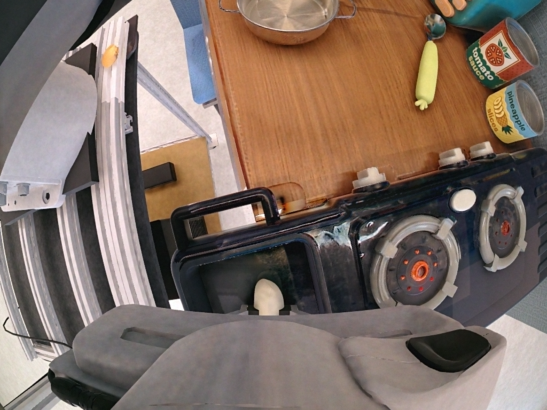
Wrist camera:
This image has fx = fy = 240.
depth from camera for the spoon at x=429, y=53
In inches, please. About 7.5 inches
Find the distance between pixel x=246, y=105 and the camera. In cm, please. About 20.7 centimeters
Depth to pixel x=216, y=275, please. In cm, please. About 19.1 centimeters
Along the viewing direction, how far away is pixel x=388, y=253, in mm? About 150 millimeters
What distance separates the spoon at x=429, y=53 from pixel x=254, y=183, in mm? About 235 millimeters
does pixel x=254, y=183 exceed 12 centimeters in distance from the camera Yes
